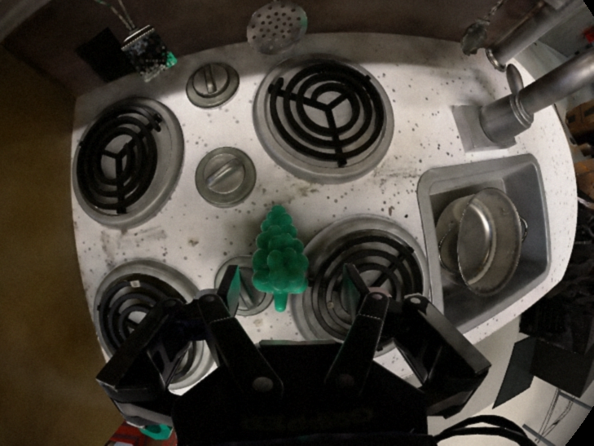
Input: Say how far the tool tip is from the hanging utensil at pixel <473, 33>. Give it in centimeters.
Output: 28.1
Input: How far do the fingertips need to slide left or right to match up with the stove knob at pixel <222, 173> in centimeters? Count right as positive.
Output: -5.3
Input: Which way must you shift to be aligned with the hanging metal utensil at pixel <251, 22>: left or right?
Output: left
Input: does the gripper need to shift left to line up with the silver pot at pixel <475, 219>
Output: no
Input: Is the pointing axis of your fingers within 3 cm of point <358, 266>?
Output: no
Input: What two moves in the plane normal to the approach direction would put the TCP in line with point <266, 301> in centimeters? Count right and down as positive.
Output: [-1.8, 4.2]
